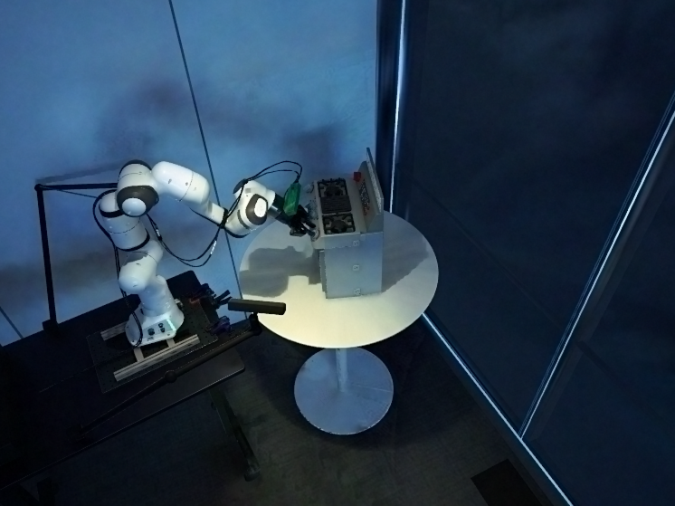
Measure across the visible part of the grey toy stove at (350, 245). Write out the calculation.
True span ≈ 52.0 cm
Edge pixels: (340, 177), (359, 296)
Span in the image = √((359 - 340)² + (296 - 177)²) = 121 px
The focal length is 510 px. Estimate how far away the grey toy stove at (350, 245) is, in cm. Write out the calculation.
Distance = focal length · true span / span in the image = 510 · 52.0 / 121 = 219.2 cm
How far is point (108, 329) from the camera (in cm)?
208.8
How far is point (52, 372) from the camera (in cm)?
196.0
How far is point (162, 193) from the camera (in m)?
1.60
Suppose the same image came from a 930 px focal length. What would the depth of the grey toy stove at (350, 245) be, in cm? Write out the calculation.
Distance = focal length · true span / span in the image = 930 · 52.0 / 121 = 399.7 cm
